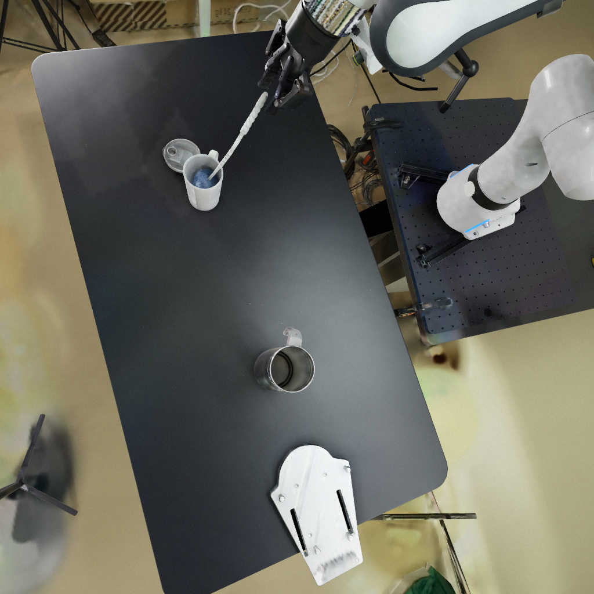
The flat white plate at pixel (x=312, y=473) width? 162 millimeters
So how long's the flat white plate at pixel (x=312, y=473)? 286 millimeters
